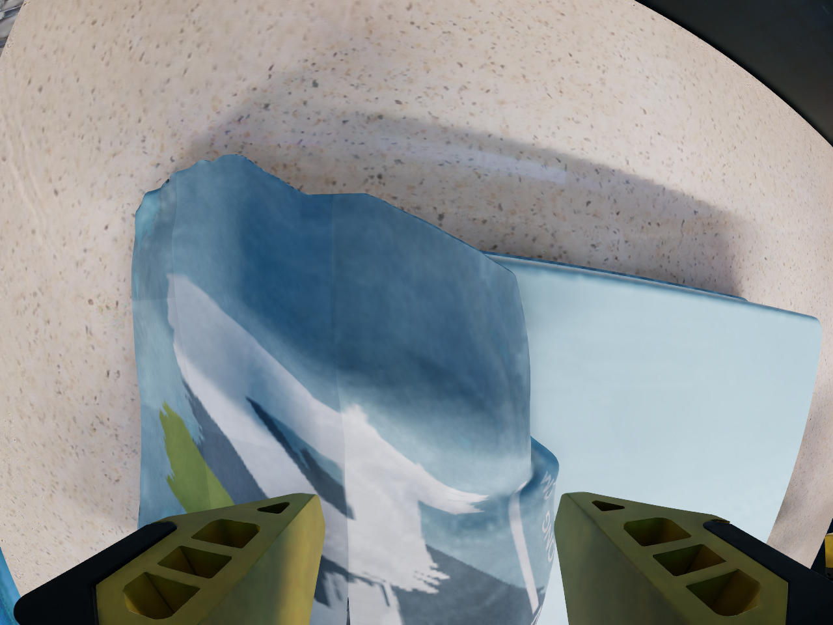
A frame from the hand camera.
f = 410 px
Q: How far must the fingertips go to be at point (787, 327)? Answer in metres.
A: 0.222 meters
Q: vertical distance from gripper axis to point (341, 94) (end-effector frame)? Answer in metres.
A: 0.120 meters up
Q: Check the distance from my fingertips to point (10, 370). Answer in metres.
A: 0.256 meters
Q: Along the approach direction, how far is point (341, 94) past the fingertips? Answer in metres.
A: 0.142 meters
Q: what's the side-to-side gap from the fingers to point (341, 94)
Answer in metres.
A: 0.050 meters to the left
